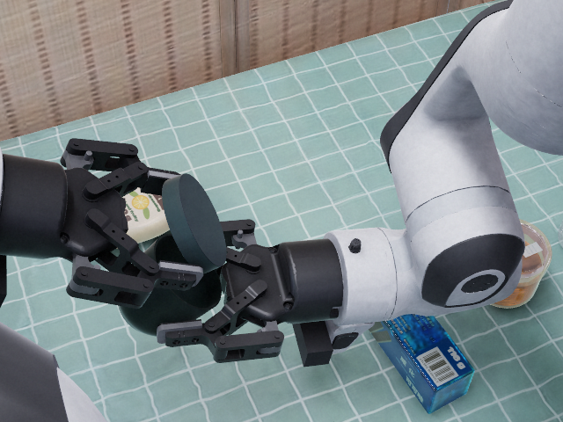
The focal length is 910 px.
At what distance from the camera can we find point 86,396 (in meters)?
0.221

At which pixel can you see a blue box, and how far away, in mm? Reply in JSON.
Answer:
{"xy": [415, 341], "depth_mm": 930}

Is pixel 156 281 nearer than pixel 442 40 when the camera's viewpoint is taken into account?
Yes

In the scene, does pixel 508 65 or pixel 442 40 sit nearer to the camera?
pixel 508 65

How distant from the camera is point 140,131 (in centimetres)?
117.6

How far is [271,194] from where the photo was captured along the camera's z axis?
111.6 cm

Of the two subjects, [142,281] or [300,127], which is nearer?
[142,281]

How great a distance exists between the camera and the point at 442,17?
4.400 ft

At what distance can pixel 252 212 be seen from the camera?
1.098 meters

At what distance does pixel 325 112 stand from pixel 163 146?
22.1cm

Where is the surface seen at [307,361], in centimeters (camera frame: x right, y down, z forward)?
(2.5, 14.3, 85.8)

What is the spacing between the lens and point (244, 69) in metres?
1.526

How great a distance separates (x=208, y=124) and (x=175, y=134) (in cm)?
4.6

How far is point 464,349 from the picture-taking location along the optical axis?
3.223 ft

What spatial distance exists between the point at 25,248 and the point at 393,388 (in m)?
0.445

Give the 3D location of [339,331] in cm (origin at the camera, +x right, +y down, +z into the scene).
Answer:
(5.4, 11.2, 84.3)

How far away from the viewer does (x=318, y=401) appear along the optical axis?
940 mm

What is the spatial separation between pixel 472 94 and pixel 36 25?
0.720 meters
